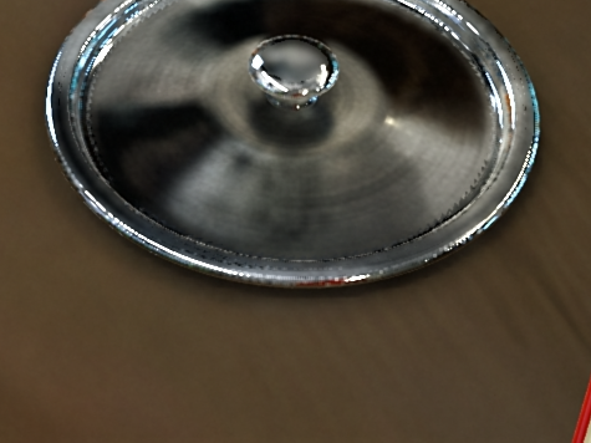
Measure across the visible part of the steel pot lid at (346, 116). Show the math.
Physical size ≈ 9.7 cm
Edges: (44, 116), (538, 116)
Size in pixels = 538 − 44 = 494 px
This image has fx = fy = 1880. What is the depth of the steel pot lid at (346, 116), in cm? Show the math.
Depth = focal length × physical size ÷ size in pixels = 1880 × 9.7 ÷ 494 = 36.9 cm
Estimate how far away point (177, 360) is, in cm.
32.7
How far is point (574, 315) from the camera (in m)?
0.336
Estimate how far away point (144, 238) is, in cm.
34.2
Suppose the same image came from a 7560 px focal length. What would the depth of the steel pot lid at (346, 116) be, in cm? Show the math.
Depth = focal length × physical size ÷ size in pixels = 7560 × 9.7 ÷ 494 = 148.4 cm
